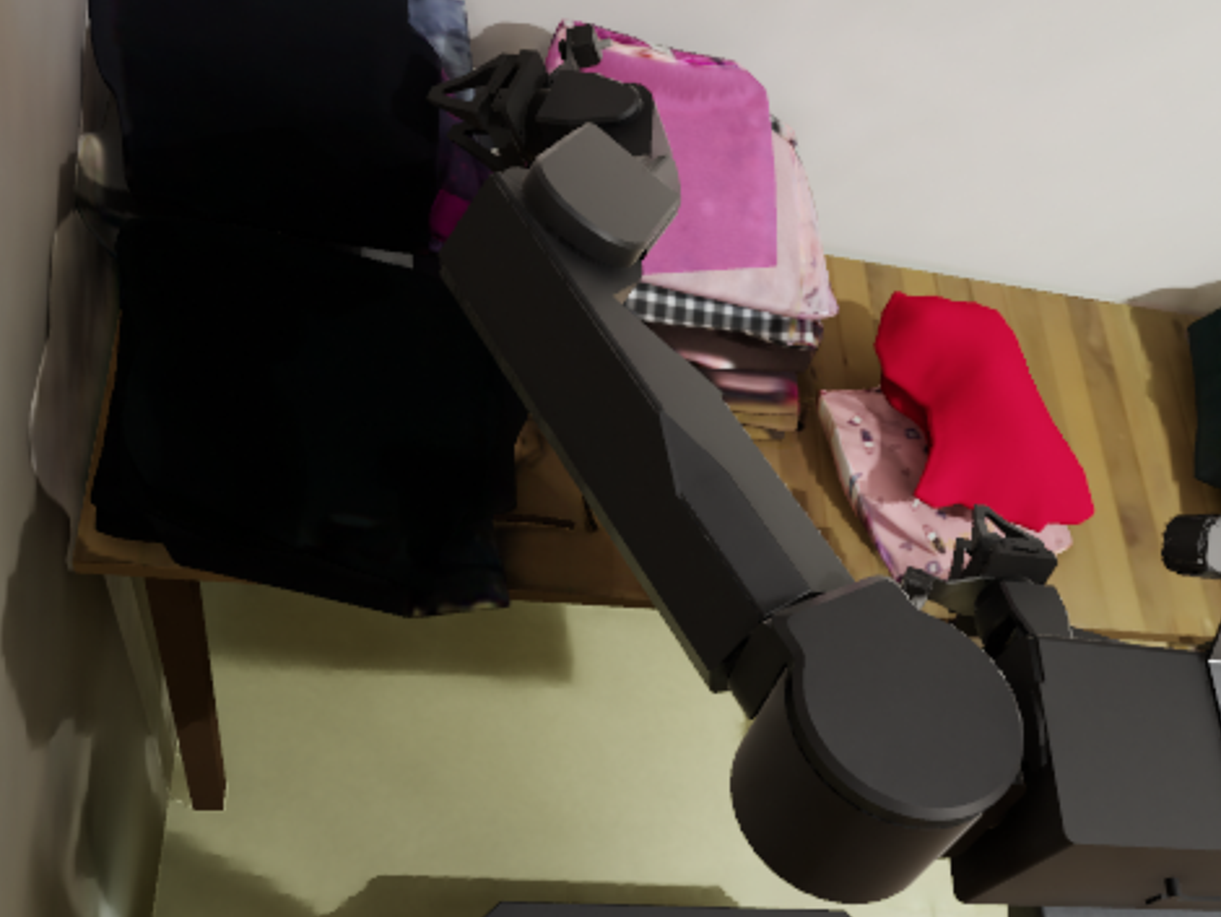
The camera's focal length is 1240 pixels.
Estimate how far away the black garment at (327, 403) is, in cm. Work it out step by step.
Physical size ~ 27.1 cm
Endpoints: (138, 350), (490, 450)
Size in the image = sqrt((490 - 138)**2 + (450 - 350)**2) = 366 px
Depth = focal length * physical size / size in the image = 1240 * 27.1 / 366 = 91.8 cm
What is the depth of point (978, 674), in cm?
61.6
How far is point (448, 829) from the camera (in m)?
1.870
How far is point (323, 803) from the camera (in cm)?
182.8
